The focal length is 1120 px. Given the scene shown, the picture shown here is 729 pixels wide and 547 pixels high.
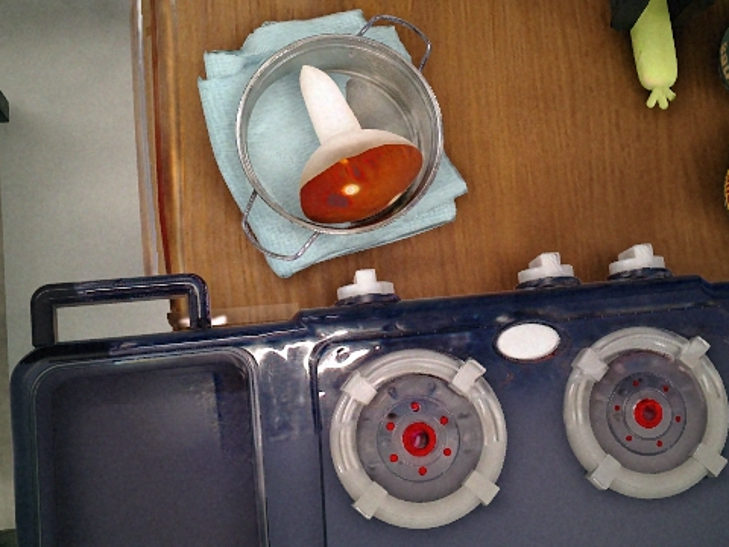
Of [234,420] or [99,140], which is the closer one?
[234,420]

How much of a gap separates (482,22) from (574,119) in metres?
0.07

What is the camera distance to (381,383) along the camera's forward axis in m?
0.51

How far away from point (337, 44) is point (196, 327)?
15.6 cm

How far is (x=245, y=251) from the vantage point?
56.6 centimetres

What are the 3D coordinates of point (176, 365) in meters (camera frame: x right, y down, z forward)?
(-0.089, 0.043, 0.532)

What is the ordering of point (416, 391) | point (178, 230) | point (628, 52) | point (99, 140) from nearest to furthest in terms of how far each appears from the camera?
1. point (416, 391)
2. point (178, 230)
3. point (628, 52)
4. point (99, 140)

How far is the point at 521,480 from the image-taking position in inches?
20.18

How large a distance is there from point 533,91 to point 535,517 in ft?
0.74

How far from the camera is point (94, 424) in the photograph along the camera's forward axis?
0.53m

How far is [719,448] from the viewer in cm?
51.6

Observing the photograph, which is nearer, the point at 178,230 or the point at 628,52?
the point at 178,230

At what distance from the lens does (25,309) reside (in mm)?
1221

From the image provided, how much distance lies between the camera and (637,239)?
1.925 ft

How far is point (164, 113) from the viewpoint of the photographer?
1.884 ft

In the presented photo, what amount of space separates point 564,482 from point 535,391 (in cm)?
4.4

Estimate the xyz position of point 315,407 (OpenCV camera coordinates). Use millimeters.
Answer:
(-23, 62, 513)

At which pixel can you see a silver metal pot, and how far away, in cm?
(377,85), 57.9 cm
